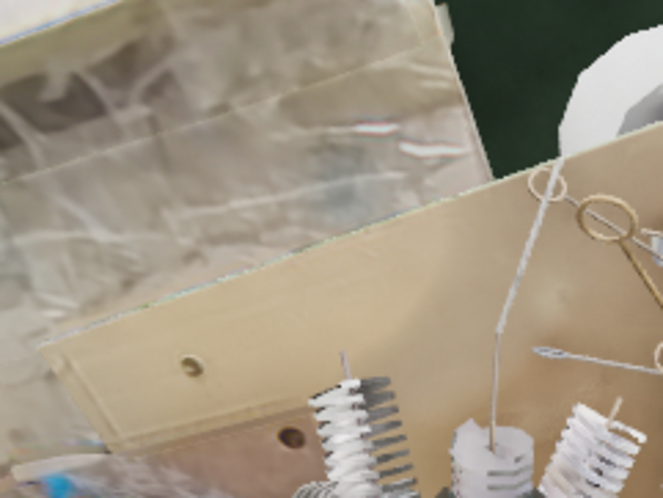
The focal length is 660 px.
[request] Depth estimate for the spot at pixel 452,411, please. [millimetres]
[reply] 240 mm
[request] How far does the spot at pixel 64,328 sit from the spot at pixel 452,411 (millimetres)?
[reply] 144 mm
[request] Give the depth of the spot at pixel 279,337 relative to the camera. [millimetres]
[reply] 242 mm
[request] Depth to the spot at pixel 64,328, please. [millimetres]
[reply] 261 mm
[request] What's the straight distance from the spot at pixel 72,177 over to the spot at pixel 279,337 (millimetres)?
[reply] 84 mm
[request] Please verify whether the lens is less than 400 mm from the spot at pixel 177,328. Reply YES or NO.
[reply] YES
